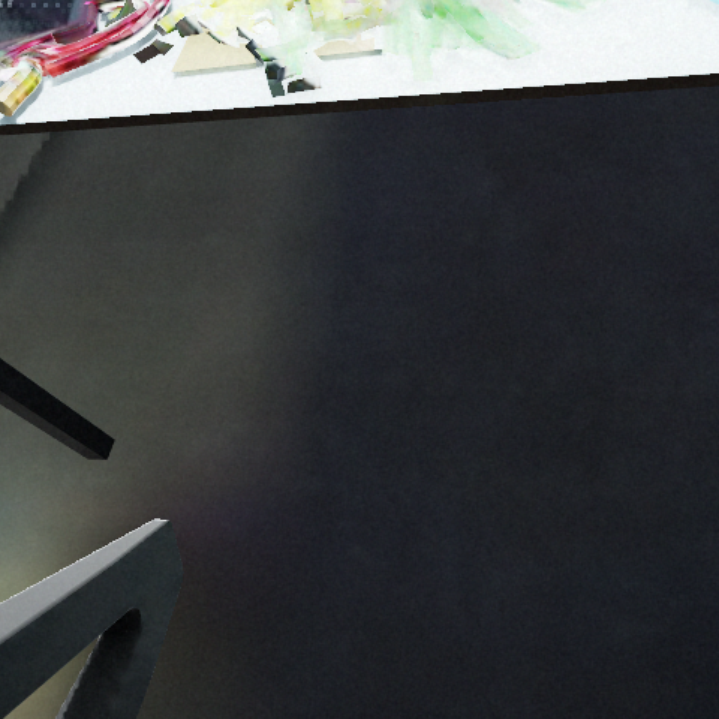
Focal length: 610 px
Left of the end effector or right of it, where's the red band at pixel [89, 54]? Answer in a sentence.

To reach the red band at pixel [89, 54], the hand has to go left.

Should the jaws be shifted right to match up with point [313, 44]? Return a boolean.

false

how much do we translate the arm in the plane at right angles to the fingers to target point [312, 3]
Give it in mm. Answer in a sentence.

Getting the TCP in line with point [312, 3] takes 85 mm to the left and 102 mm up.

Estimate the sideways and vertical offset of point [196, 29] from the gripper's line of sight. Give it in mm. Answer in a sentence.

Before approaching point [196, 29], the arm must first move 157 mm to the left and 90 mm up.

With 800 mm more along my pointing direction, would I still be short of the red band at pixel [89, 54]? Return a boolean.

false

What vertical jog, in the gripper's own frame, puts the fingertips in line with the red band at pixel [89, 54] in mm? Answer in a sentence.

The up/down move of the end effector in its own frame that lines it up with the red band at pixel [89, 54] is 77 mm up.

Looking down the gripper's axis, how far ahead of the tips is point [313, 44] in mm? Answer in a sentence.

Ignoring sideways offset, point [313, 44] is ahead of the fingertips along the tool axis by 295 mm.

